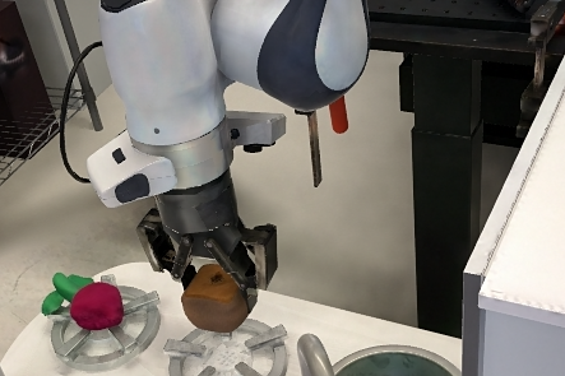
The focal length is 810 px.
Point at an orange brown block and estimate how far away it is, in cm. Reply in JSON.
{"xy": [205, 292], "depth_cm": 81.2}
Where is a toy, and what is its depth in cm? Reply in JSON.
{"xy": [103, 314], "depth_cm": 91.9}
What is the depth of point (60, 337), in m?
0.957
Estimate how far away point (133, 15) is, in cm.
60.9
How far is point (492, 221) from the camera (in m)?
0.428
